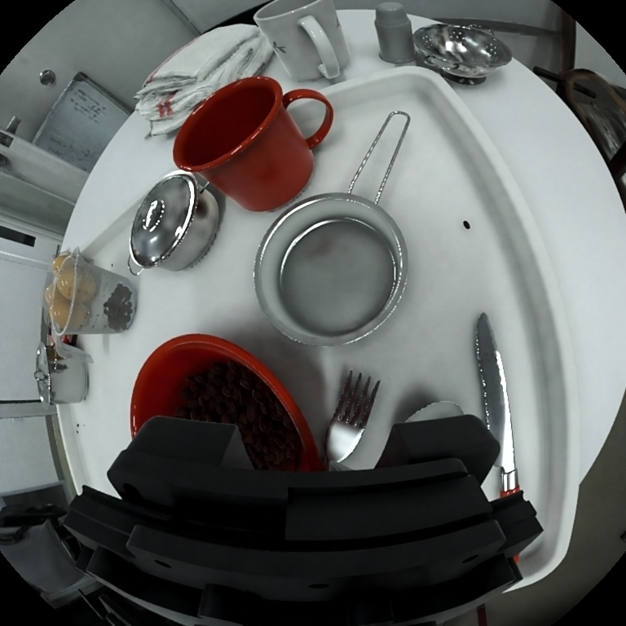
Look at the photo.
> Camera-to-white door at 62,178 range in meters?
0.436
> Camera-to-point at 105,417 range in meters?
0.273
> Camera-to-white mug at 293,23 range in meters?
0.148
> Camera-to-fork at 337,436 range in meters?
0.172
